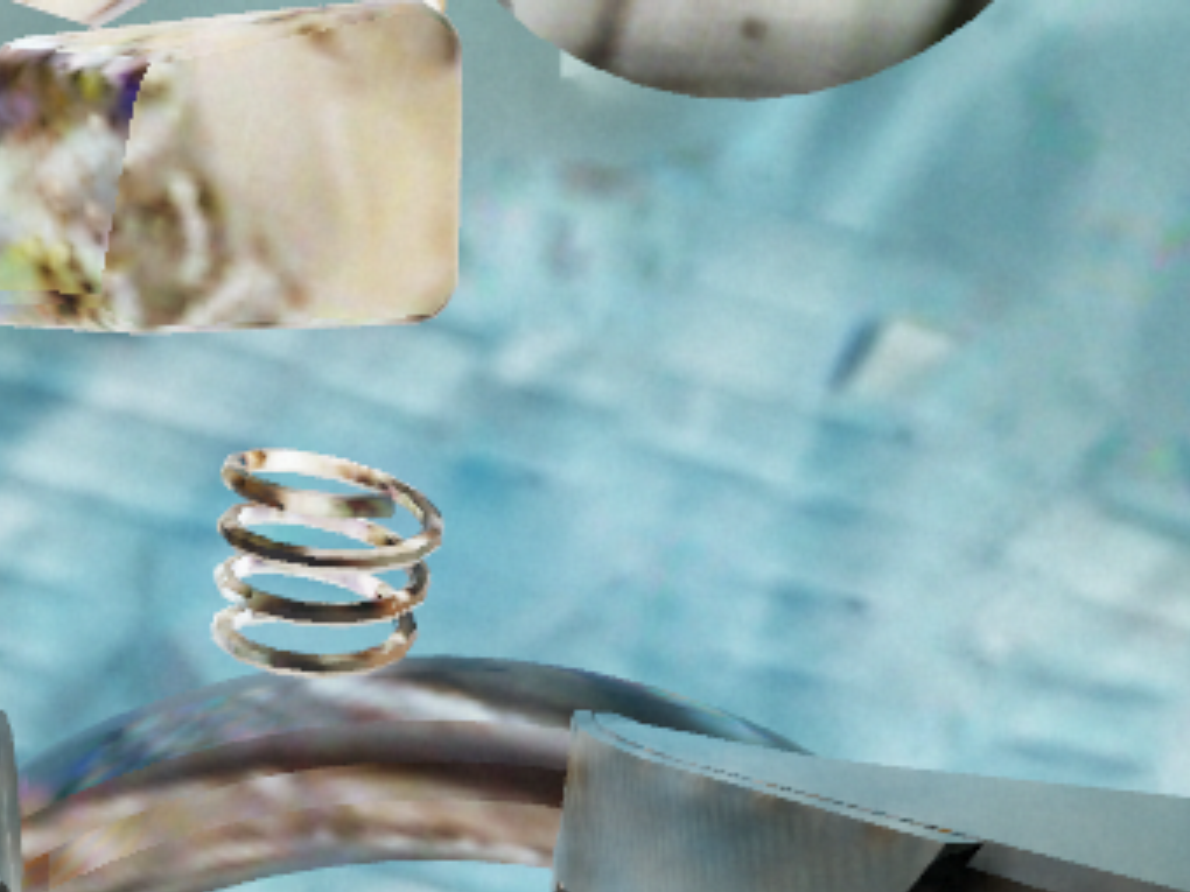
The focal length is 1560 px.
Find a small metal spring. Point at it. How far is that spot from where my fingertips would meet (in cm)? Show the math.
Where the fingertips would meet: at (280, 816), depth ≈ 9.6 cm
Small metal spring: at (267, 550), depth ≈ 13.4 cm
Forward = object depth − fingertip depth = 13.4 − 9.6 = 3.8 cm
Right of the fingertips ≈ -0.3 cm
Down from the fingertips ≈ -1.5 cm
Straight-line distance = √(forward² + right² + down²) = √(3.8² + (-0.3)² + (-1.5)²) = 4.1 cm
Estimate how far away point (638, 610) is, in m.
0.159
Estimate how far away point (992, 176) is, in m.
0.149
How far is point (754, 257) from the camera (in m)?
0.151
